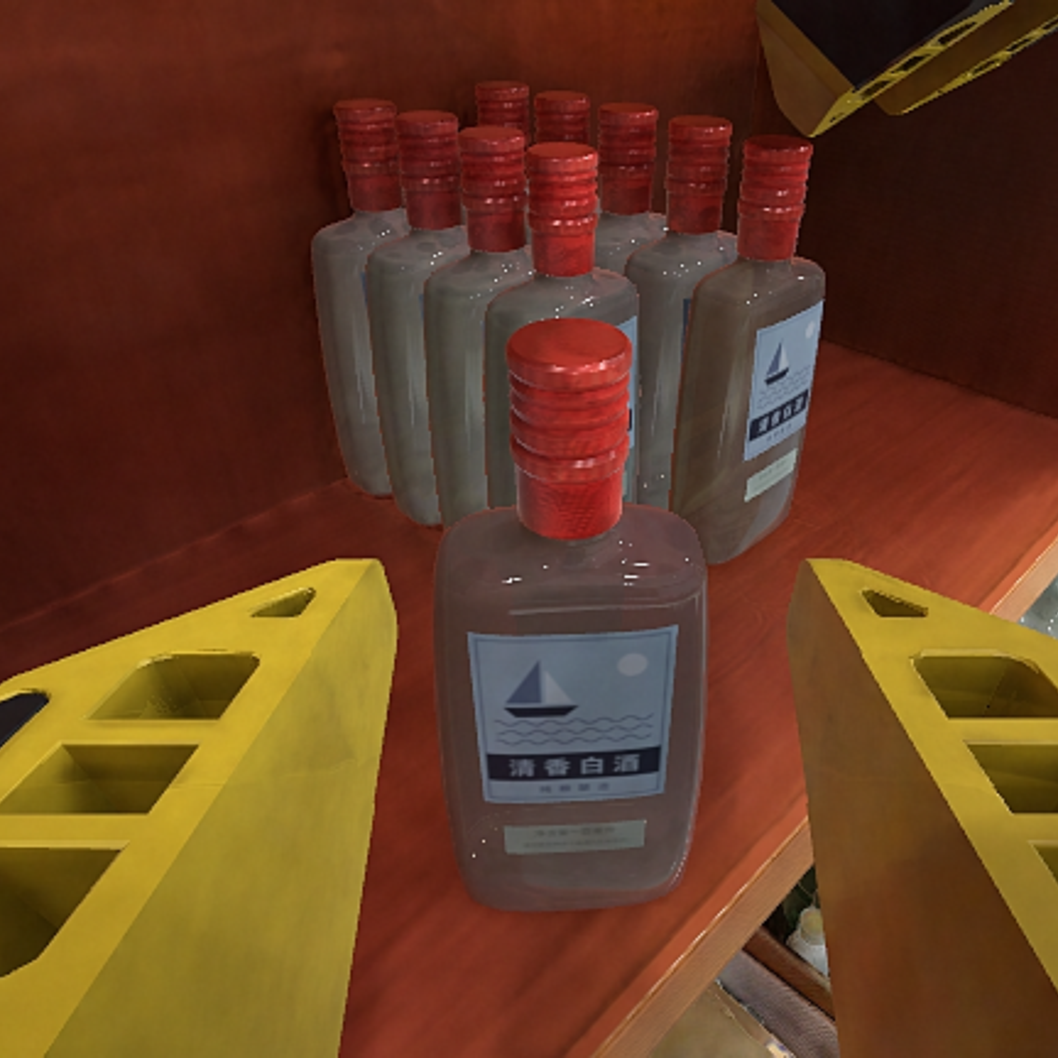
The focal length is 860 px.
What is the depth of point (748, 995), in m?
1.083
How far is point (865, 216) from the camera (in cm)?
49.0
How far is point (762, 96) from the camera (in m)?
0.503
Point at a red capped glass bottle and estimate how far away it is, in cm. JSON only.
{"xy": [750, 375], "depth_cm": 30.3}
